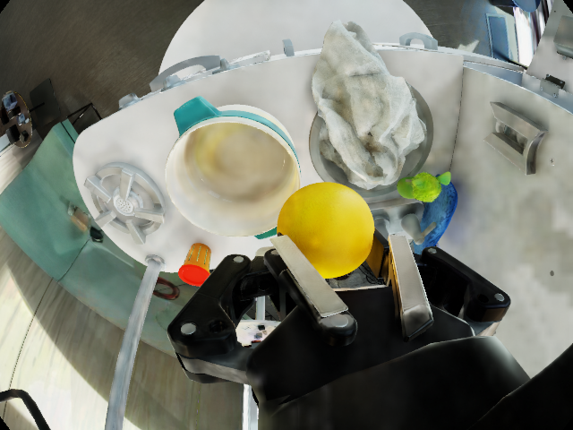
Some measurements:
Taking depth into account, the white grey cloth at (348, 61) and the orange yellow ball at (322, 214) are 0.163 m apart.
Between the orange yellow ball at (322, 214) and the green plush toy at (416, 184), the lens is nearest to the orange yellow ball.
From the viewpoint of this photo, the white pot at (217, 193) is 0.273 m away.
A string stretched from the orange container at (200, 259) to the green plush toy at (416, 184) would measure 0.315 m.
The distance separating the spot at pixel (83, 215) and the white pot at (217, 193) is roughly 1.683 m.
